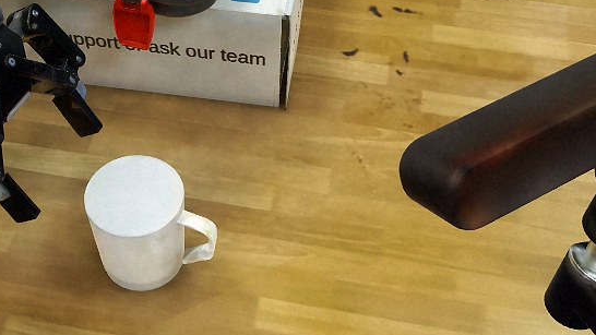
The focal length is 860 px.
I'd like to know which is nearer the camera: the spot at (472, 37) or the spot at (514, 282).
spot at (514, 282)
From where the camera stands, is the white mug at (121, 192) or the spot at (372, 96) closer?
white mug at (121, 192)
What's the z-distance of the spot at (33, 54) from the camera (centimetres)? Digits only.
76.4
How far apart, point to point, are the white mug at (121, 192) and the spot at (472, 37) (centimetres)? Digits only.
40.6
